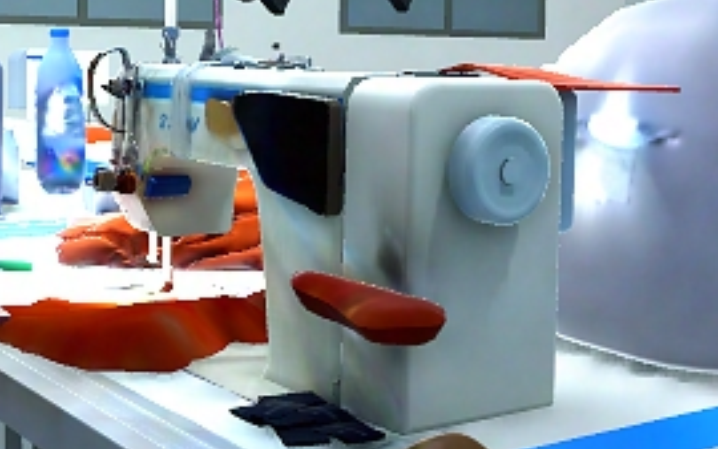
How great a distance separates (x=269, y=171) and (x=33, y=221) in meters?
0.943

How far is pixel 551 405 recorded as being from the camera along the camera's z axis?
2.909ft

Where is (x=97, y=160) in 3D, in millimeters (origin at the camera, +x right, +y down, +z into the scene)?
(-555, -137, 2811)

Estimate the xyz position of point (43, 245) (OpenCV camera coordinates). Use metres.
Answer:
(-0.372, 0.024, 1.576)

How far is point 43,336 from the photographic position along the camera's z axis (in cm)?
103.6

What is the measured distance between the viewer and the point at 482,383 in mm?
847

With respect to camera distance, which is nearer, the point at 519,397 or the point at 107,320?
the point at 519,397

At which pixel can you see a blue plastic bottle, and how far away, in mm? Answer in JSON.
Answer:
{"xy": [59, 110], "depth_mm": 2058}

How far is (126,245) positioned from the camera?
142.2 cm

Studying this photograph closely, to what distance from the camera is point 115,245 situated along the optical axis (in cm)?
143.8

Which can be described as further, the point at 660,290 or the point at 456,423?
the point at 660,290

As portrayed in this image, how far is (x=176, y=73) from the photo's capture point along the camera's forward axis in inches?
42.75

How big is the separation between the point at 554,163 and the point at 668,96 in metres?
0.150

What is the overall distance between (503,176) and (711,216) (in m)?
0.217

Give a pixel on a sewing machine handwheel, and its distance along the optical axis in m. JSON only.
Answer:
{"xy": [506, 189], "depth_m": 0.811}

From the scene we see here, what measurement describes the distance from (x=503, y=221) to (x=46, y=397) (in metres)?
0.337

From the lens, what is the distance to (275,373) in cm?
94.4

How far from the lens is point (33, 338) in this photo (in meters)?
1.041

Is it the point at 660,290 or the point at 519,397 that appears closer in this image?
the point at 519,397
